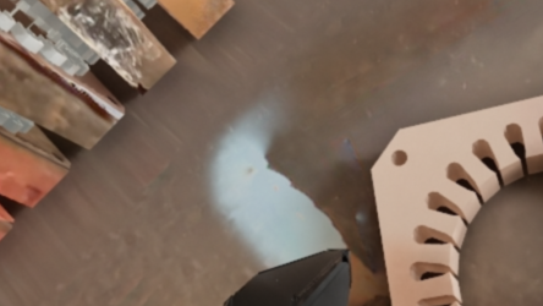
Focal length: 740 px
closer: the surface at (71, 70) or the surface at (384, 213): the surface at (384, 213)
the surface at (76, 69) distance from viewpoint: 13.1 in
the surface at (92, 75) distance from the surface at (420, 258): 7.6 in
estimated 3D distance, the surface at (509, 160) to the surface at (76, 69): 7.3 in
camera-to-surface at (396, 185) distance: 11.2 in
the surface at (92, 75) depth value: 15.0 in
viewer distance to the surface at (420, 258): 10.7 in
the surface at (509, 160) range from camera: 10.7 in
